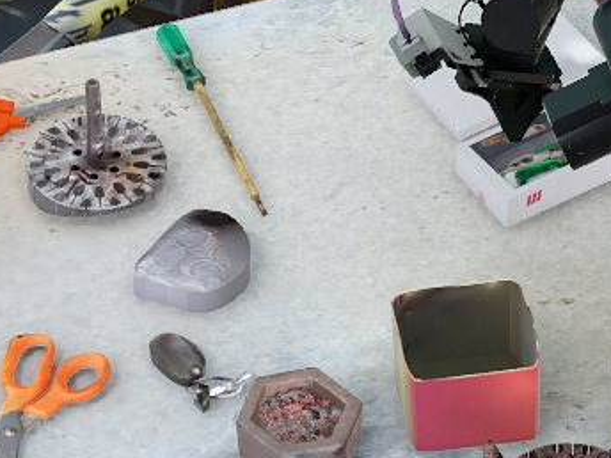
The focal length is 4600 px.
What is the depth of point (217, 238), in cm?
427.4
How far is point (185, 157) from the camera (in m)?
4.409
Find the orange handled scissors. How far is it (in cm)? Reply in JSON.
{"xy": [41, 400], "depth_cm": 412.9}
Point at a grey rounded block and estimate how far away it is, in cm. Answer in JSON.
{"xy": [205, 238], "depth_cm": 427.4}
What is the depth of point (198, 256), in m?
4.255
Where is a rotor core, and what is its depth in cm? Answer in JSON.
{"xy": [64, 187], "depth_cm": 433.1}
